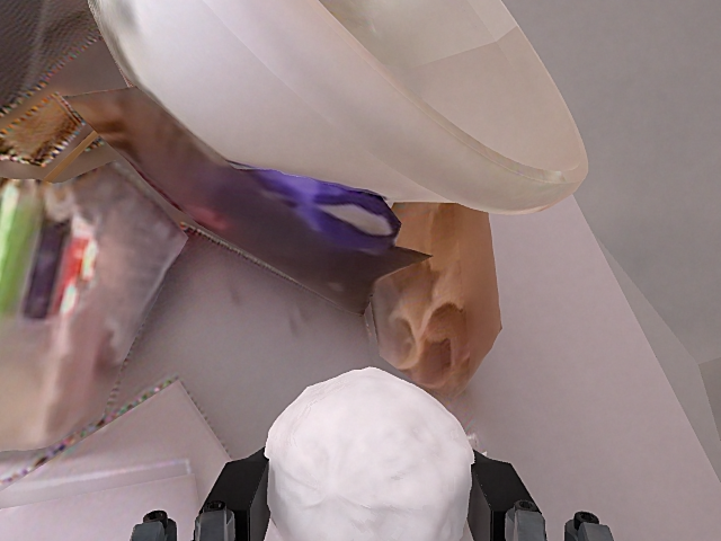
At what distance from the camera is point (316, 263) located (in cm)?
35.4

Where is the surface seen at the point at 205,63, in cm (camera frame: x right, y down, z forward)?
(-6.7, -8.9, 21.9)

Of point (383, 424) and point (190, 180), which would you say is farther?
point (190, 180)

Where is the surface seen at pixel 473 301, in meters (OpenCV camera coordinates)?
(0.104, 0.028, 0.463)

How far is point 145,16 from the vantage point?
224mm

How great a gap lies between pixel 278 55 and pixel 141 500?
20.4 cm

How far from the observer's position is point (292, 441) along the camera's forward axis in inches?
5.80

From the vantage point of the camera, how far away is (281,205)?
0.313m

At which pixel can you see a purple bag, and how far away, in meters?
(327, 218), 0.316 meters

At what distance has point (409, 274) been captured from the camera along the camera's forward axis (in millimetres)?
400

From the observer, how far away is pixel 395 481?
0.137 meters

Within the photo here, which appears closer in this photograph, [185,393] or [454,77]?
[185,393]

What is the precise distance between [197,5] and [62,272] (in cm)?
14.8

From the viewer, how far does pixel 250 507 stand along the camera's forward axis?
12.9cm

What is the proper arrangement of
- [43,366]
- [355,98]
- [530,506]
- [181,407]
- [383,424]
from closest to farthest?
[530,506] < [383,424] < [355,98] < [43,366] < [181,407]

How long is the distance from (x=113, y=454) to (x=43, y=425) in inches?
1.34

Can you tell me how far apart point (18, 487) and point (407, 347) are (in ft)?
0.861

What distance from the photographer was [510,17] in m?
0.438
